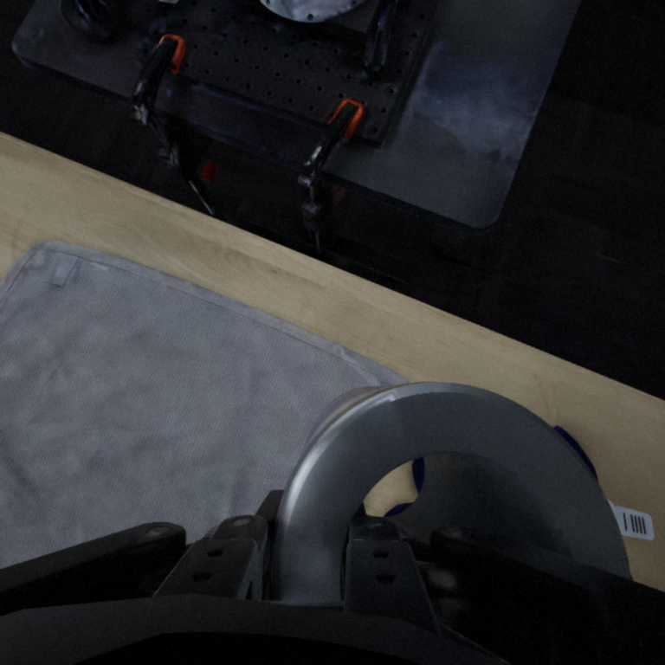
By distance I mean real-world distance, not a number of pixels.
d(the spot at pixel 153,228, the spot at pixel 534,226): 125.9 centimetres
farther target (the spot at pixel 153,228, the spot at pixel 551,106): the spot at pixel 551,106
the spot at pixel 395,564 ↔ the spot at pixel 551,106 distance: 171.1 centimetres
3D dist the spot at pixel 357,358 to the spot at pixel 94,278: 27.5 centimetres
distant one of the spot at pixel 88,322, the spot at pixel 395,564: the spot at pixel 88,322
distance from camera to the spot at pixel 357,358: 39.0 centimetres
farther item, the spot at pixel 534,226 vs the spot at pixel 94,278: the spot at pixel 534,226
